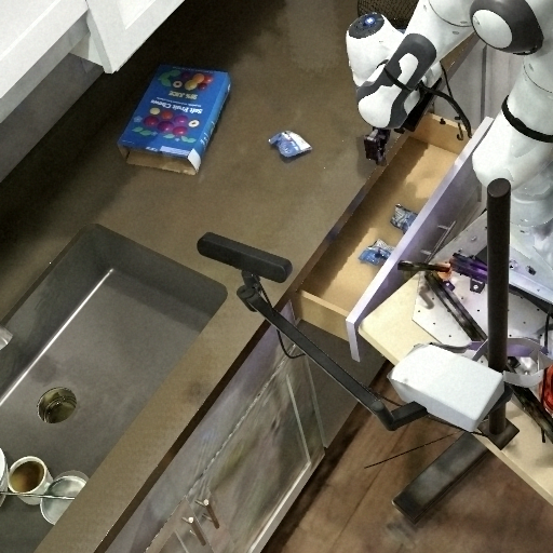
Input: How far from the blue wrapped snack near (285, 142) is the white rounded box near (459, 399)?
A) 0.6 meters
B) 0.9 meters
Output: B
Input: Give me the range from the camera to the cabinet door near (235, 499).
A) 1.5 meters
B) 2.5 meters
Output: B
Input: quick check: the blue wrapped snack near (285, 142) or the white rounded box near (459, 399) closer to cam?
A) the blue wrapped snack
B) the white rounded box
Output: B
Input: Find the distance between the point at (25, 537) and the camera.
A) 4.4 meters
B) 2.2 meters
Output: B
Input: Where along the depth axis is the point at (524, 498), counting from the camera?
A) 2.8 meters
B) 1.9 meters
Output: A
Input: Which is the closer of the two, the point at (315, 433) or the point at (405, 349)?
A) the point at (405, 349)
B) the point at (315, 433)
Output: A
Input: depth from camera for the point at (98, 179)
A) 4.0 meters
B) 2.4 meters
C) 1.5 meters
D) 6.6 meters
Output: B
